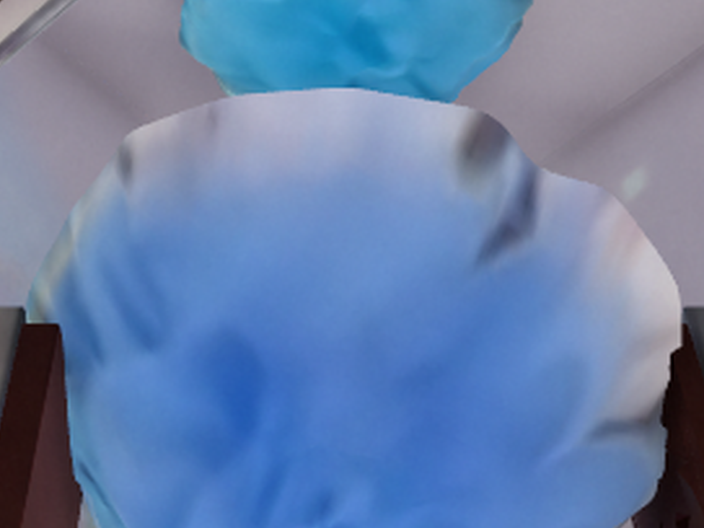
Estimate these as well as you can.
<question>the camera and the spot at pixel (596, 420) more than 20 cm apart?</question>
<answer>no</answer>
<question>the camera and the spot at pixel (275, 342) more than 30 cm apart?</question>
<answer>no</answer>
<question>the camera and the blue fabric flower at (482, 399) more than 8 cm apart?</question>
<answer>yes</answer>
<question>the camera and the spot at pixel (643, 34) more than 10 cm apart?</question>
<answer>yes</answer>
<question>the camera and the spot at pixel (591, 428) more than 6 cm apart?</question>
<answer>yes</answer>
